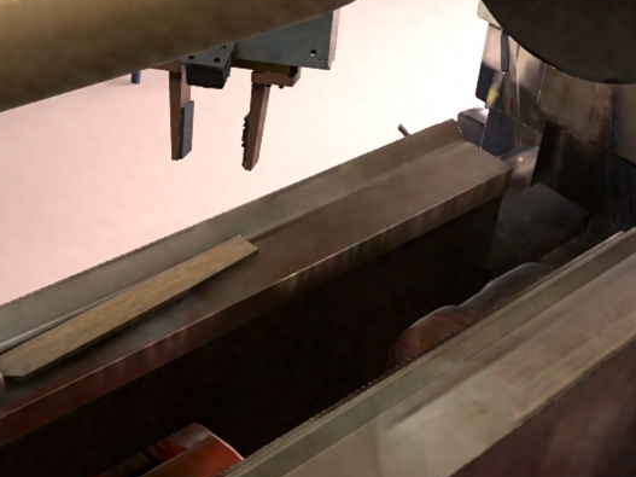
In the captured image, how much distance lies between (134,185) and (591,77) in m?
1.690

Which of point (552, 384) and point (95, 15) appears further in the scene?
point (552, 384)

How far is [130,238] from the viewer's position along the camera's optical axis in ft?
6.636

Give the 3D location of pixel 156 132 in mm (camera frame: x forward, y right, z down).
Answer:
(2379, -413, -271)

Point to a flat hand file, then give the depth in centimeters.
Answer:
(182,274), 62.1 centimeters

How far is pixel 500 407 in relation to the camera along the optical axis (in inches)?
21.76

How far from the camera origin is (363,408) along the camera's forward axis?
0.537 metres

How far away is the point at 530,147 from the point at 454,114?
1571 mm

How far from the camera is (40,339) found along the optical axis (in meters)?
0.559

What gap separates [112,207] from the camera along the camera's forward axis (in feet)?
6.922

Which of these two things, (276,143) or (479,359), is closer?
(479,359)

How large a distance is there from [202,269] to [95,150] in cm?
174.7

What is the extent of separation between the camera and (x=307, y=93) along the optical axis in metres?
2.594

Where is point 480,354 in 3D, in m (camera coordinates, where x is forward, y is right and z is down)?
(0.588, 0.104, 0.074)

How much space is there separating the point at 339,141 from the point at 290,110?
0.648 ft

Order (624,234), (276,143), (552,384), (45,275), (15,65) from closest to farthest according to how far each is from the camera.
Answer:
(15,65) → (552,384) → (624,234) → (45,275) → (276,143)

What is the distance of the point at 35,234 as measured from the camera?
2.011 metres

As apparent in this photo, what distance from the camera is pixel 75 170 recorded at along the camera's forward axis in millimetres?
2216
